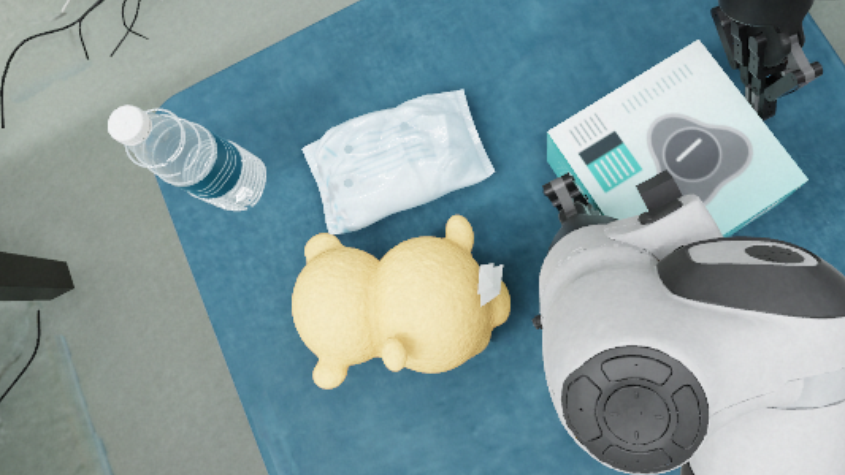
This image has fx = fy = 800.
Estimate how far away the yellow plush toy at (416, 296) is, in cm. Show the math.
Actual size ≈ 19.4 cm
Edges: (293, 315), (503, 284)
Apparent size = √((503 - 293)² + (315 - 284)²) = 212 px
Distance = focal length × actual size / apparent size = 800 × 19.4 / 212 = 73.2 cm
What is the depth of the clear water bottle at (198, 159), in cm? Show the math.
Actual size ≈ 6.0 cm
Edges: (183, 189), (212, 132)
Apparent size = √((212 - 183)² + (189 - 132)²) = 64 px
Distance = focal length × actual size / apparent size = 800 × 6.0 / 64 = 75.0 cm
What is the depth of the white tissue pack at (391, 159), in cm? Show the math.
Actual size ≈ 17.8 cm
Edges: (318, 188), (475, 128)
Apparent size = √((475 - 318)² + (188 - 128)²) = 168 px
Distance = focal length × actual size / apparent size = 800 × 17.8 / 168 = 84.8 cm
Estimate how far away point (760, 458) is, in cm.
42.7
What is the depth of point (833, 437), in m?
0.423
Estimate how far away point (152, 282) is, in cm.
161.0
